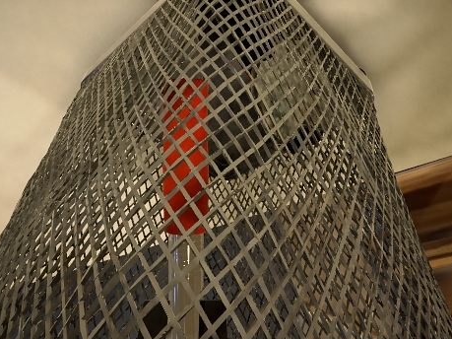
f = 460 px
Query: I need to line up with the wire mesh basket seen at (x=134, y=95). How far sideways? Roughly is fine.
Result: Left 1 centimetre.
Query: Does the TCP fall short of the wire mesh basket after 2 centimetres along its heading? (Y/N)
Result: N.
